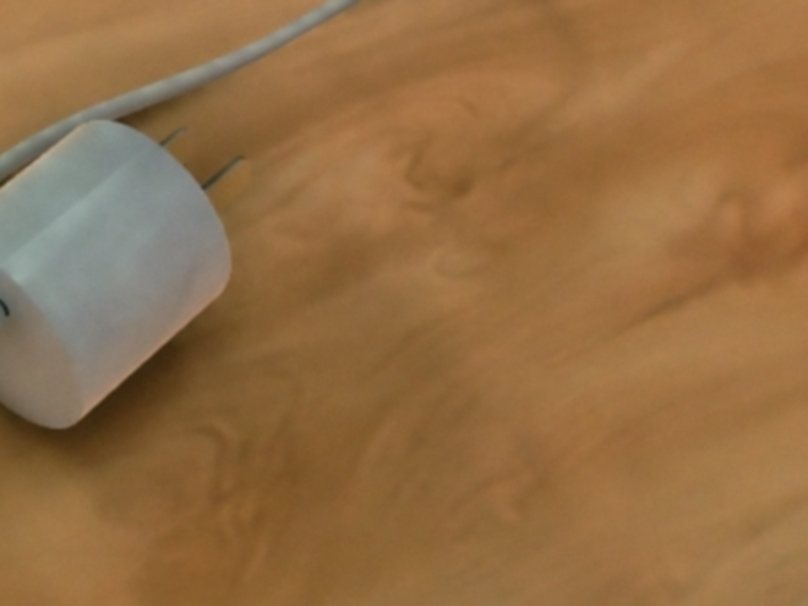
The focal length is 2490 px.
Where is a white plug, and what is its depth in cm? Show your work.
Location: (137, 246)
Edge pixels: (6, 182), (157, 351)
Size in pixels = sqrt((157 - 6)^2 + (351 - 182)^2) = 227 px
True size ≈ 3.4 cm
Distance from the camera = focal length * true size / size in pixels = 2490 * 3.4 / 227 = 37.3 cm
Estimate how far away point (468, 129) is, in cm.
43.3
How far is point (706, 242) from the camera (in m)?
0.425
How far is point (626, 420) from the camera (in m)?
0.403
